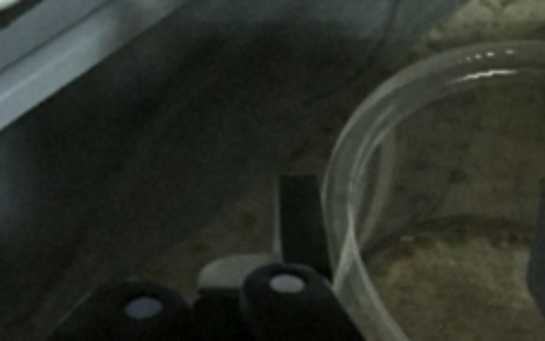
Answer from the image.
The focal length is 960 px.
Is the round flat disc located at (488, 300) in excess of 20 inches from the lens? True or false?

false

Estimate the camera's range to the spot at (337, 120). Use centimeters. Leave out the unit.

36.0

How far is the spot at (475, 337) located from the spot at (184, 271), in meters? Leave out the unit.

0.093

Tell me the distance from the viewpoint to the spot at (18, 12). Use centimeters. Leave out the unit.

32.2

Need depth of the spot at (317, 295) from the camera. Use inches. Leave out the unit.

4.8

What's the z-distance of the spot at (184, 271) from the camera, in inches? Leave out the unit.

12.0

